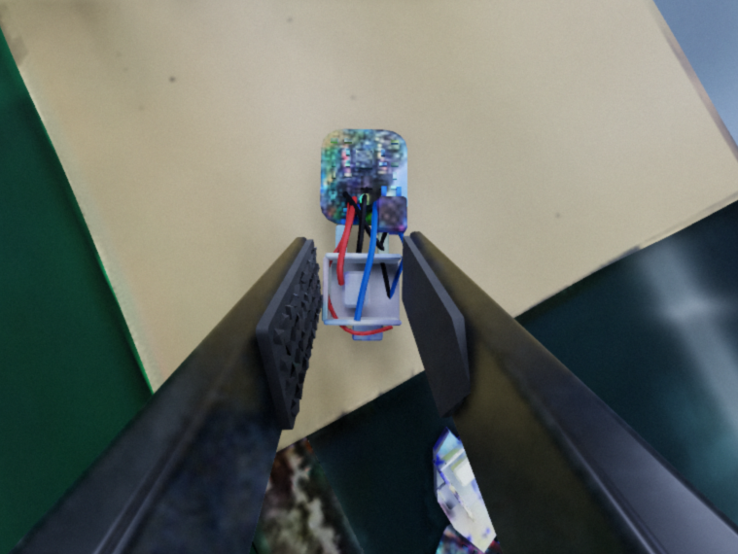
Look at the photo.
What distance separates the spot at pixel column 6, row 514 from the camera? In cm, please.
Approximately 14.9 centimetres.
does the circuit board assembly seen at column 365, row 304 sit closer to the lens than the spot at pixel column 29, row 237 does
yep
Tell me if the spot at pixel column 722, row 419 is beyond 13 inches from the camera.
nope
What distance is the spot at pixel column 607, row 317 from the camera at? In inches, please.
It's 6.5 inches away.
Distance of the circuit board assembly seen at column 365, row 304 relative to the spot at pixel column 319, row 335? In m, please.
Just about 0.061 metres.
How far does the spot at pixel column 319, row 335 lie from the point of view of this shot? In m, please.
Around 0.149 metres.
